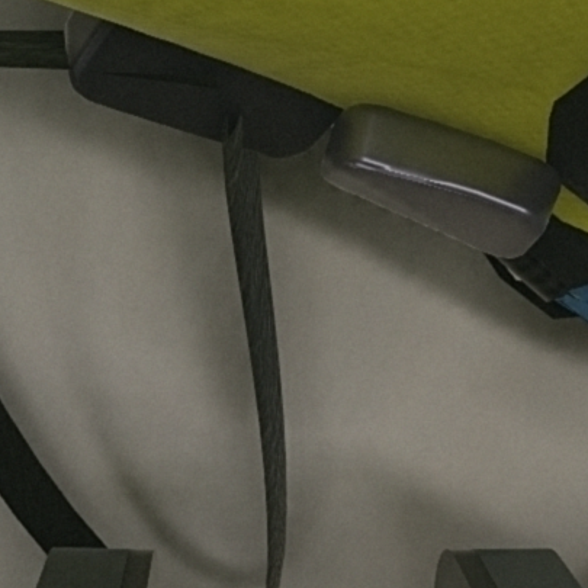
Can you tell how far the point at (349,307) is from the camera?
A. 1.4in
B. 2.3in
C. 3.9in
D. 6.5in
C.
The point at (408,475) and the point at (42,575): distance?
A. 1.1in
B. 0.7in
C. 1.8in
C.
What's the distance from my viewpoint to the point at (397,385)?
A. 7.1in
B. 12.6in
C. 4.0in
C.
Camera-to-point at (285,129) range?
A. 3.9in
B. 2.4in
B.
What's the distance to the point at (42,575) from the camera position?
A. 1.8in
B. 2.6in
B.
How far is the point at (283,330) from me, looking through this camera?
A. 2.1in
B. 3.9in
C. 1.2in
B.
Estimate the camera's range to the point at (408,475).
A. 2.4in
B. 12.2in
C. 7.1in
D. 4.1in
D.
